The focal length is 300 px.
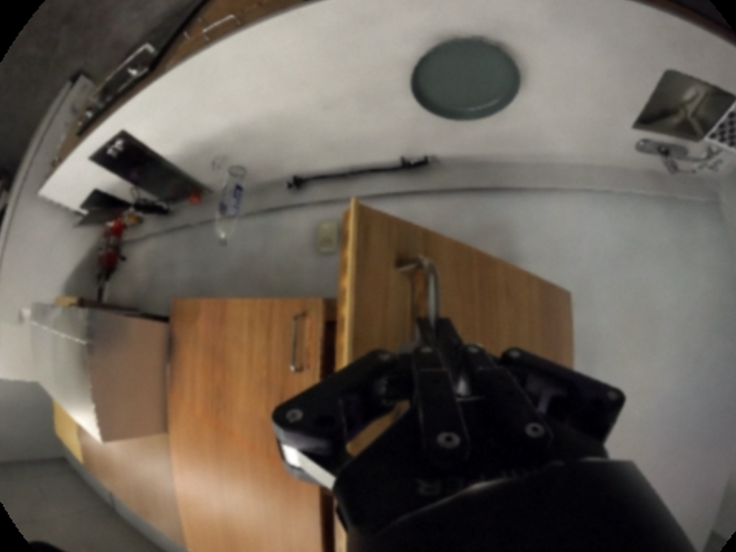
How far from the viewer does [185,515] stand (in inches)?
20.74

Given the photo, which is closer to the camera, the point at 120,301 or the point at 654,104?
the point at 654,104

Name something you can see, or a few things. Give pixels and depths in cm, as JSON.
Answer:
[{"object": "dark green plate", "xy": [474, 81], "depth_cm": 56.2}, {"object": "water bottle", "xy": [225, 228], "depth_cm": 89.8}]

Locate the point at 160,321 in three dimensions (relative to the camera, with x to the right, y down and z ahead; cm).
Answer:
(-54.7, 11.7, 65.6)

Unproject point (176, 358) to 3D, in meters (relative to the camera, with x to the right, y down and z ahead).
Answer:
(-0.482, 0.205, 0.629)

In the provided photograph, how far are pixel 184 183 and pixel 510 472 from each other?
4.300 ft

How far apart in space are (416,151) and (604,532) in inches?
37.67

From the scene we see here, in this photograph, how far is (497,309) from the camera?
0.264 metres

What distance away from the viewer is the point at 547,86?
0.530 metres

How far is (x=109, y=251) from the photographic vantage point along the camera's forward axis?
1.222m

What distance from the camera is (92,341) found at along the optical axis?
0.441 m

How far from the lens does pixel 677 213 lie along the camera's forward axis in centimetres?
65.6

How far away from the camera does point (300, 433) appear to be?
77 millimetres

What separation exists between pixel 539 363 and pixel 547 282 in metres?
0.310

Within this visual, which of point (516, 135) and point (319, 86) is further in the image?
point (516, 135)

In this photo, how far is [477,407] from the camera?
89mm

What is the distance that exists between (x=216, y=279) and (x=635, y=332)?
1483mm

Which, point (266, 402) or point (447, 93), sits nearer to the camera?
point (266, 402)
